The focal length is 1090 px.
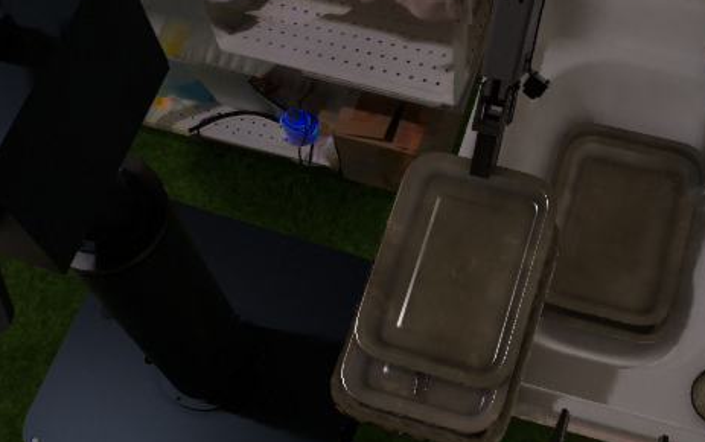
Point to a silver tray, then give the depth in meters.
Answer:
(421, 281), 1.256 meters

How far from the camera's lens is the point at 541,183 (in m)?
1.26

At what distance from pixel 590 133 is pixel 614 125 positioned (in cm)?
4.7

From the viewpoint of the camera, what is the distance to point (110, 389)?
75.62 inches

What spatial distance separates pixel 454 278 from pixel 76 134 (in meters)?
0.44

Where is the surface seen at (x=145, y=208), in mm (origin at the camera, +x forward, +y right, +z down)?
(1376, -255, -15)

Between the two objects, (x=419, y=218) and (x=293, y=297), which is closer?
(x=419, y=218)

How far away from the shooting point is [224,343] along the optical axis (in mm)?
1735

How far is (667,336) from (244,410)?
78.6 centimetres

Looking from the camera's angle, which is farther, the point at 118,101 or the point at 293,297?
the point at 293,297

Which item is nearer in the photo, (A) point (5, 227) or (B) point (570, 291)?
(A) point (5, 227)

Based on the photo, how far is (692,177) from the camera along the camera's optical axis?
146.3cm

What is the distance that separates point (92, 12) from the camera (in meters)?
1.09

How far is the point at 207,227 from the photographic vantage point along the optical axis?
203.6 cm

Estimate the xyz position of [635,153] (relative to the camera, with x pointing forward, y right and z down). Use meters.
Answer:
(1.490, 0.391, -0.094)

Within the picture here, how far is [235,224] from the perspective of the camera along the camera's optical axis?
6.669ft

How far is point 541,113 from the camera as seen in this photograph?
1.48 m

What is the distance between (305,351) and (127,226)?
2.031ft
